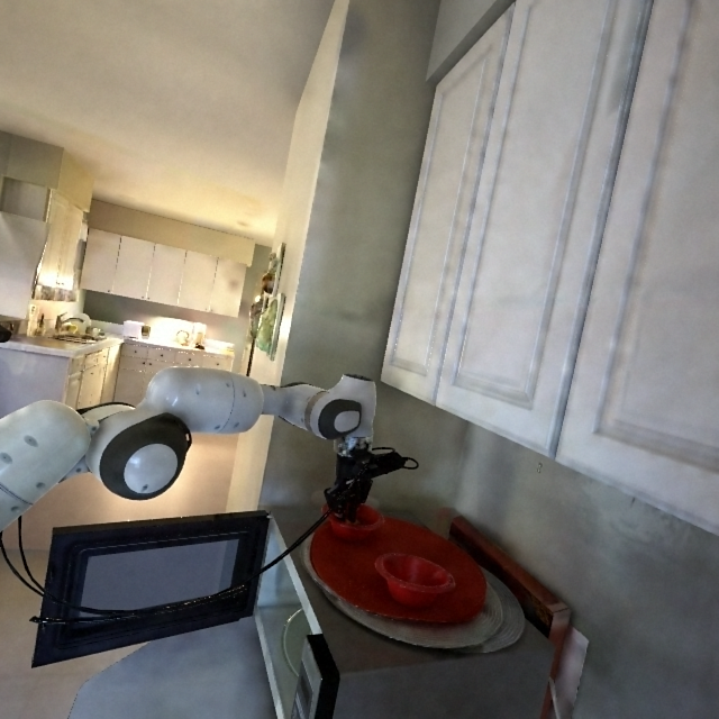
the grey place mat at pixel 417,634/the point at 707,292 farther from lens: The grey place mat at pixel 417,634.
viewer distance to the red place mat at pixel 396,521: 116.2 cm.
depth at the cupboard door at pixel 497,336: 72.4 cm.
Euclidean the cupboard door at pixel 497,336–the rectangular panel at pixel 570,672: 68.9 cm.
the rectangular panel at pixel 570,672 distance from lens: 85.9 cm.
sensor-to-red bowl at pixel 417,572 distance: 87.8 cm.
